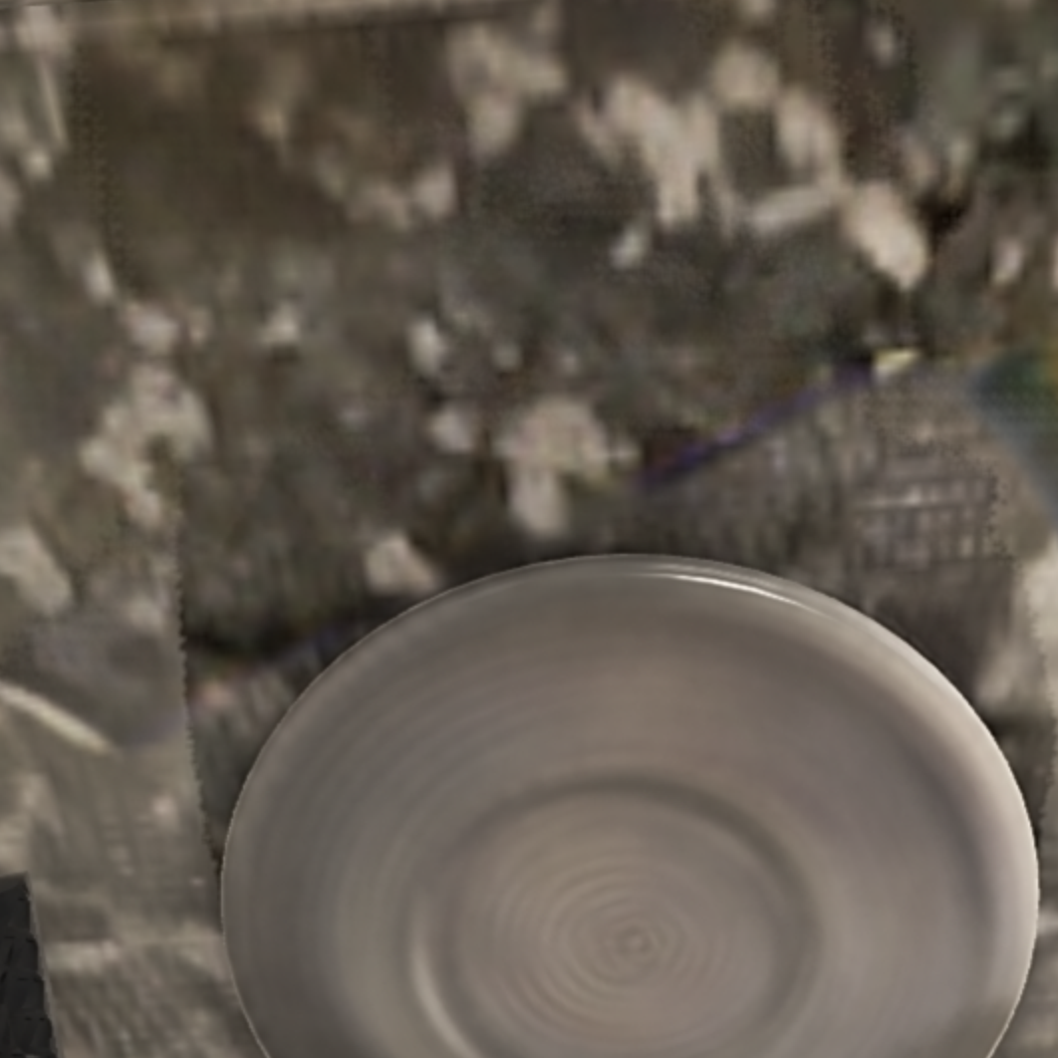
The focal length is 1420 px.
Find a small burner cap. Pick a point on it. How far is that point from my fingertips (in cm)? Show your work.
Where the fingertips would meet: pixel (620, 1047), depth ≈ 12.2 cm
Small burner cap: pixel (688, 923), depth ≈ 13.0 cm
Forward = object depth - fingertip depth = 13.0 - 12.2 = 0.8 cm
Right of the fingertips ≈ 0.6 cm
Down from the fingertips ≈ -0.9 cm
Straight-line distance = sqrt(forward^2 + right^2 + down^2) = sqrt(0.8^2 + 0.6^2 + (-0.9)^2) = 1.3 cm
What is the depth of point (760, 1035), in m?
0.136
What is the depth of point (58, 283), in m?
0.109
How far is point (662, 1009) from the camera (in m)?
0.135
